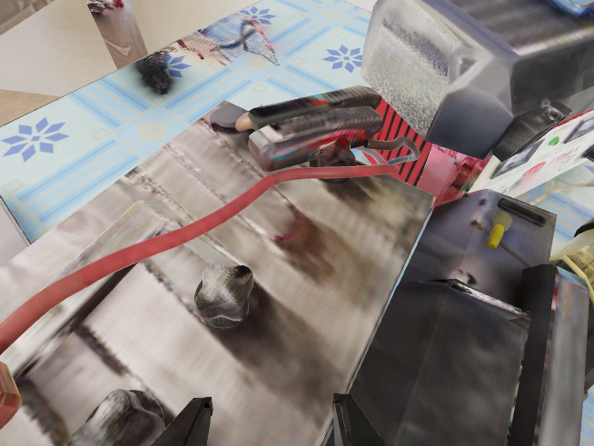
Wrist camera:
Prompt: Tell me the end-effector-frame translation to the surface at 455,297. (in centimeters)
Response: right: 9.2 centimeters / down: 4.1 centimeters / forward: 9.0 centimeters

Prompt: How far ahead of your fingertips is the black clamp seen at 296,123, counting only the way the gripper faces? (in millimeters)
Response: 90 millimeters

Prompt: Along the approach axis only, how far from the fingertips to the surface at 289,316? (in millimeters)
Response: 37 millimeters

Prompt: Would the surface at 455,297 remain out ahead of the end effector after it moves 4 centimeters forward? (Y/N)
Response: Y

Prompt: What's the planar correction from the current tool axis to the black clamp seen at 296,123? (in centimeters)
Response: right: 0.4 centimeters / up: 5.6 centimeters

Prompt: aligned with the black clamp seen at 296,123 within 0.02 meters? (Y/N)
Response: N

